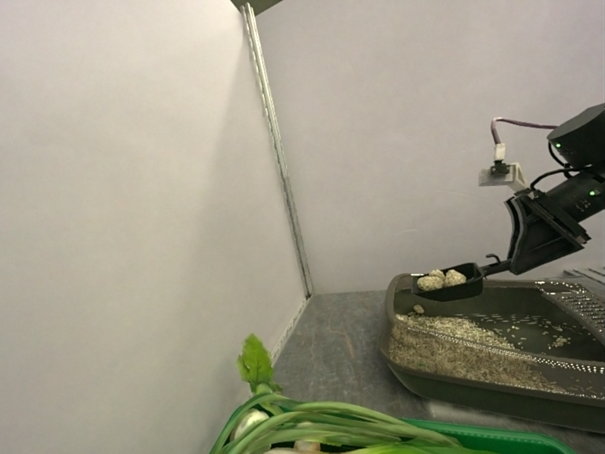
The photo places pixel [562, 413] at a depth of 256 millimeters.
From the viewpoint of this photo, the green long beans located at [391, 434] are 235 millimeters away.
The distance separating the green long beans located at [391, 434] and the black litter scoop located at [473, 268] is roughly 323 millimeters.
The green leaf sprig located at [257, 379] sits 334 millimeters from the camera.
